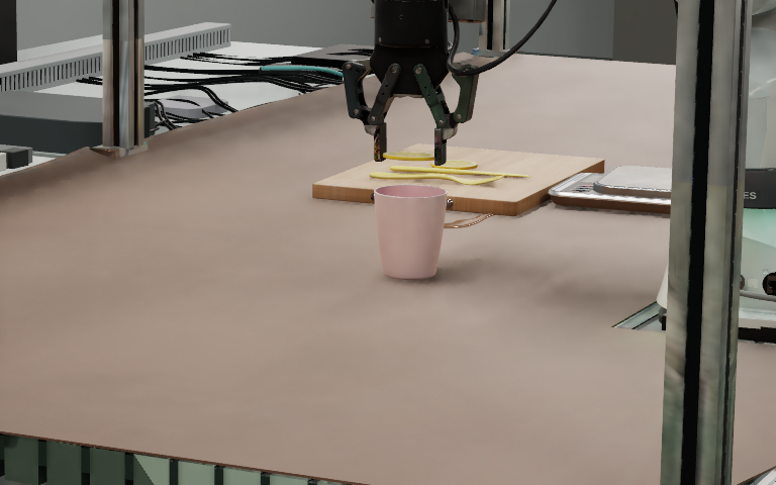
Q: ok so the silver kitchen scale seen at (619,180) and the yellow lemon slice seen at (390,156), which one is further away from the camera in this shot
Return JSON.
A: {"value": "silver kitchen scale"}
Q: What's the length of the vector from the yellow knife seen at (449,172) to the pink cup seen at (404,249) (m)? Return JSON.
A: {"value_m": 0.5}
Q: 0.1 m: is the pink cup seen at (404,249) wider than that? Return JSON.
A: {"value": false}
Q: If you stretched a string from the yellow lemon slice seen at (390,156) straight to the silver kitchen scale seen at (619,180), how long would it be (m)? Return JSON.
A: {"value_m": 0.5}
